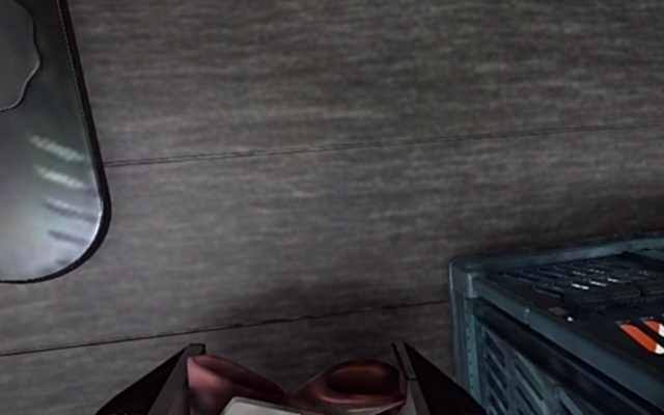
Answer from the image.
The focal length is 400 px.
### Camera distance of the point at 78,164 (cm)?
17.1

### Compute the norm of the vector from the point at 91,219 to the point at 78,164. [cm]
2.4

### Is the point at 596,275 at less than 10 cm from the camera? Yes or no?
no

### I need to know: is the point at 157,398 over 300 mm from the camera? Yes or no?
no

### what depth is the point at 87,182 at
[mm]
172

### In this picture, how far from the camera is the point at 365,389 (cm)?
15.4

